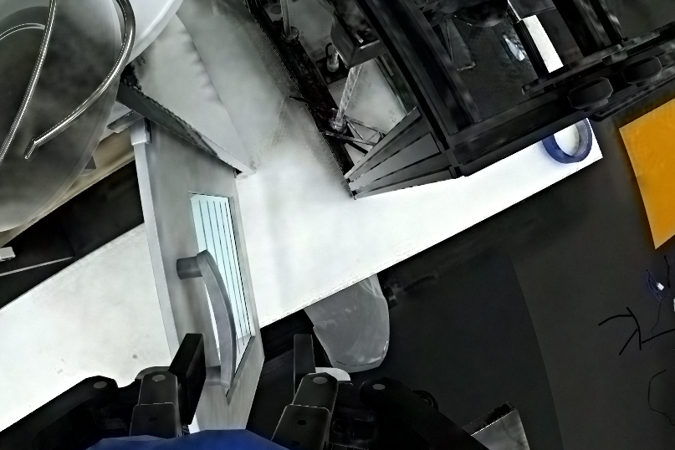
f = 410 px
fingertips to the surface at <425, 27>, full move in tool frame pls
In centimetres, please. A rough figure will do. 8 cm right; 15 cm up; 2 cm forward
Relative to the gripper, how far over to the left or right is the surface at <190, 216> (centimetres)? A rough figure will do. 6 cm left
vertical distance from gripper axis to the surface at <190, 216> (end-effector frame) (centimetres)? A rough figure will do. 4 cm up
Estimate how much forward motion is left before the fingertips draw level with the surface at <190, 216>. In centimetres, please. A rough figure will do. 16 cm
